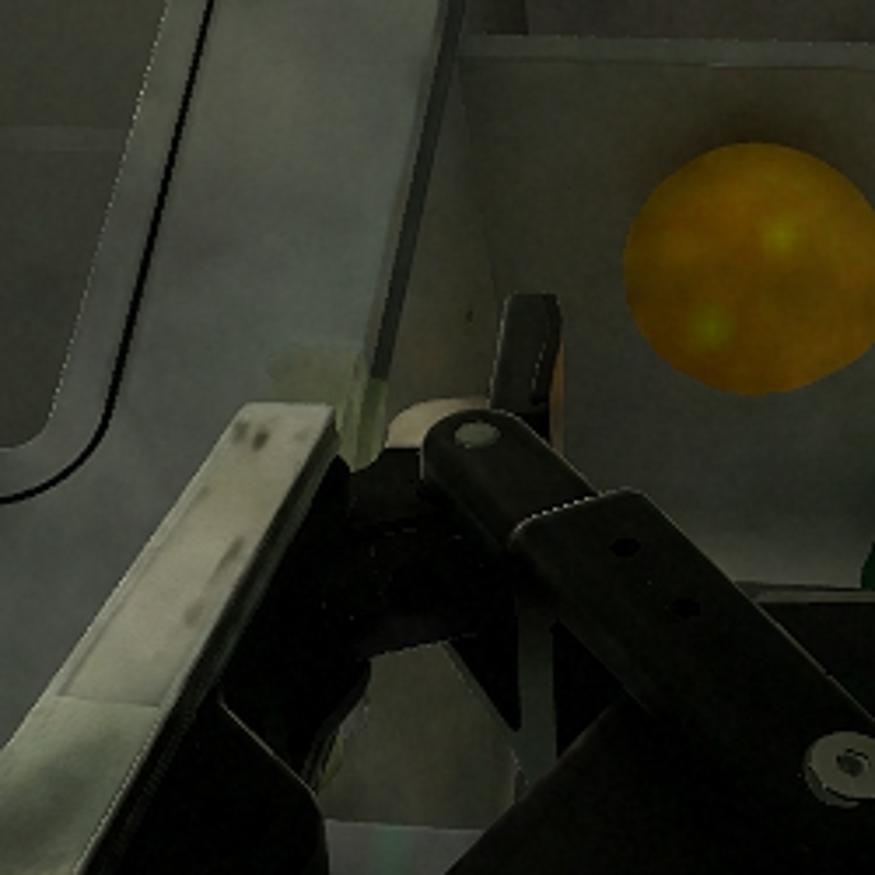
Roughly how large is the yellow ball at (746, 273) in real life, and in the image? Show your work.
Actual size ≈ 6.3 cm
Endpoints: (637, 328), (874, 210)
Apparent size = √((874 − 637)² + (328 − 210)²) = 265 px
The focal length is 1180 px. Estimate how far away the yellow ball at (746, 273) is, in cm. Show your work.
Distance from the camera = focal length × actual size ÷ apparent size = 1180 × 6.3 ÷ 265 = 28.1 cm
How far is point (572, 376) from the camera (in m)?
0.386
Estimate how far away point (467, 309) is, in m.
0.310
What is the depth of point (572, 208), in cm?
32.1
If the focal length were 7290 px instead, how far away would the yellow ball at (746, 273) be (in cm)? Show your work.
Distance from the camera = focal length × actual size ÷ apparent size = 7290 × 6.3 ÷ 265 = 173.3 cm
